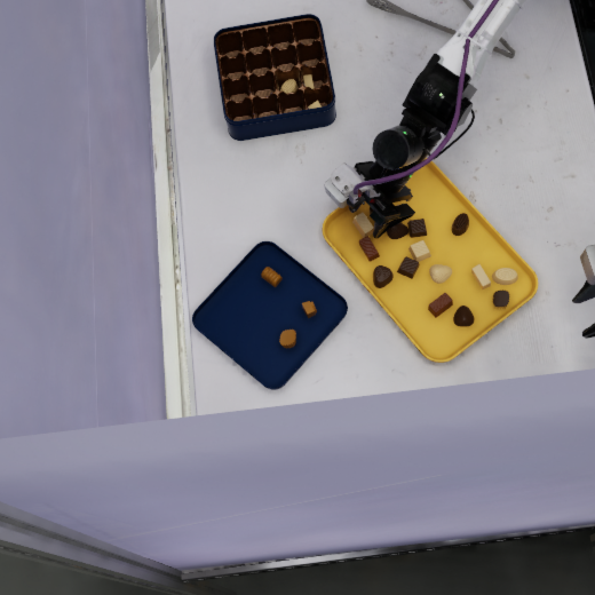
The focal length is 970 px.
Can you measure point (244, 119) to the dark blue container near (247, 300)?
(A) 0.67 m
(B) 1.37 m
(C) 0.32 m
C
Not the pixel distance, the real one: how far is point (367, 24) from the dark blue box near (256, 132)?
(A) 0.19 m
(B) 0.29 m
B
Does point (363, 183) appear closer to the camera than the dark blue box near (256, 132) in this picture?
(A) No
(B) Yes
B
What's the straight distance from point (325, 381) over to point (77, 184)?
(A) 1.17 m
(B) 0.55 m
B
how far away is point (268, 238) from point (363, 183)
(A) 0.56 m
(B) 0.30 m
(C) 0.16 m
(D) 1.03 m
B
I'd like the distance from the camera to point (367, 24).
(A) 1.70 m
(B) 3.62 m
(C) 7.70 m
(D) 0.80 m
A
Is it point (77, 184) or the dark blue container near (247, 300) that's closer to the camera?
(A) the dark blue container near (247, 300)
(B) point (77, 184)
B
